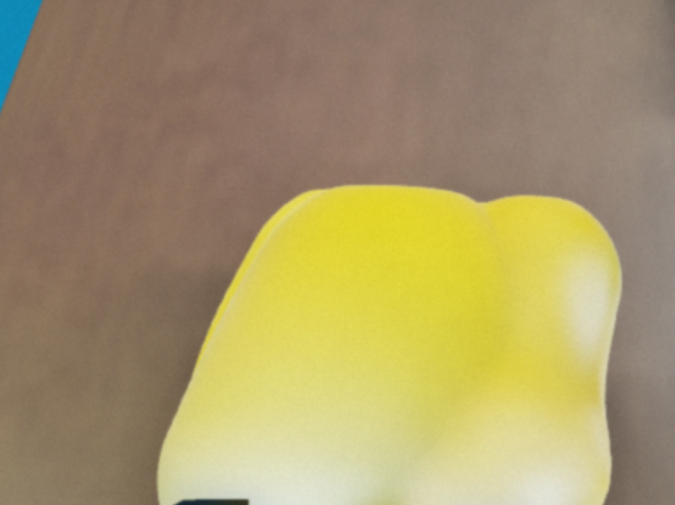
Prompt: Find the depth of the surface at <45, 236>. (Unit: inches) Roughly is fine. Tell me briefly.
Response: 8 in from the camera.

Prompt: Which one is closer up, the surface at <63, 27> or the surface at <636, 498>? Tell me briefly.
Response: I'd say the surface at <636, 498>.

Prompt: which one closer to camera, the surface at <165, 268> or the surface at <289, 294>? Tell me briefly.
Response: The surface at <289, 294>, by the look of it.

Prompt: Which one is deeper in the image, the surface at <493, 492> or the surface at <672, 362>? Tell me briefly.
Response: The surface at <672, 362> is farther.

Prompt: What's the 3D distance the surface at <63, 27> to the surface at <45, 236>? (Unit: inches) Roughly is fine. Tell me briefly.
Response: I'd say 2 in.

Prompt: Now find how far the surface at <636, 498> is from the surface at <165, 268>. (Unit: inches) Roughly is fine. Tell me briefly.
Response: That's roughly 3 in.

